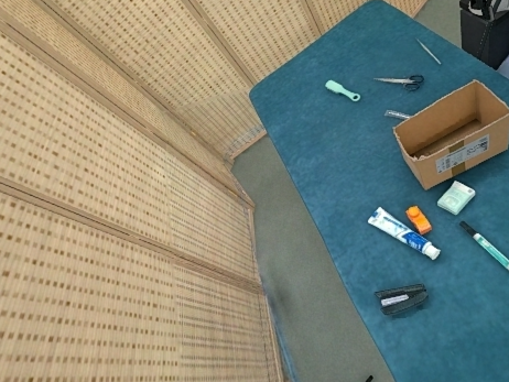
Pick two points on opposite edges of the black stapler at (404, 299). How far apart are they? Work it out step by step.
True size ≈ 10.9 cm
Opposite edges: (382, 304), (428, 294)
Apparent size = √((428 − 382)² + (304 − 294)²) = 47 px
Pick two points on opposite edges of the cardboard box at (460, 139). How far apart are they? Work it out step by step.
True size ≈ 20.1 cm
Opposite edges: (438, 100), (475, 165)
Apparent size = √((475 − 438)² + (165 − 100)²) = 75 px
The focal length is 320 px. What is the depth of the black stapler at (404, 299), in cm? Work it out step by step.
Distance from the camera = focal length × true size / apparent size = 320 × 10.9 / 47 = 74.2 cm
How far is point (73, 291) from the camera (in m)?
0.866
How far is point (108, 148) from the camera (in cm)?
119.0
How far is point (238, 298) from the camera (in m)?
1.555
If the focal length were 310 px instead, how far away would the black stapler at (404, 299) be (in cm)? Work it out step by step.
Distance from the camera = focal length × true size / apparent size = 310 × 10.9 / 47 = 71.9 cm
